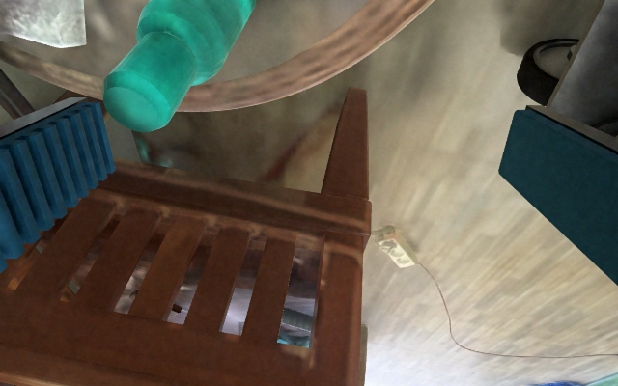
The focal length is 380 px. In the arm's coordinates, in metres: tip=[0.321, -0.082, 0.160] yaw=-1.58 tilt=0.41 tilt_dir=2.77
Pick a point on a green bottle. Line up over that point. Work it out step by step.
Green bottle: pixel (182, 36)
Where the gripper would land: above the picture
Offset right in the picture ≈ -0.073 m
Offset up in the picture ≈ -0.027 m
Picture right, in the arm's axes = (cos(yaw), sin(yaw)) = (cos(-1.58), sin(-1.58)) = (-0.009, -1.000)
Picture up, in the arm's axes = (-sin(yaw), cos(yaw)) = (1.000, -0.009)
Move = offset right * picture right + offset up * picture up = -0.073 * (-0.009, -1.000) + (-0.027) * (1.000, -0.009) = (-0.026, 0.073) m
Target = tip + move = (0.321, -0.082) + (-0.026, 0.073) = (0.295, -0.009) m
Length of the move = sqrt((-0.026)^2 + 0.073^2) = 0.077 m
Lined up to begin with (within 0.02 m)? 0.077 >= 0.02, so no
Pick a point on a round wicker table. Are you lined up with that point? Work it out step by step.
Round wicker table: pixel (325, 53)
Where the gripper would land: above the picture
Offset right in the picture ≈ -0.014 m
Offset up in the picture ≈ -0.075 m
Picture right, in the arm's axes = (cos(yaw), sin(yaw)) = (cos(-1.58), sin(-1.58)) = (-0.009, -1.000)
Picture up, in the arm's axes = (-sin(yaw), cos(yaw)) = (1.000, -0.009)
Move = offset right * picture right + offset up * picture up = -0.014 * (-0.009, -1.000) + (-0.075) * (1.000, -0.009) = (-0.075, 0.015) m
Target = tip + move = (0.321, -0.082) + (-0.075, 0.015) = (0.246, -0.067) m
Length of the move = sqrt((-0.075)^2 + 0.015^2) = 0.076 m
Lined up (within 0.02 m)? 0.076 >= 0.02, so no
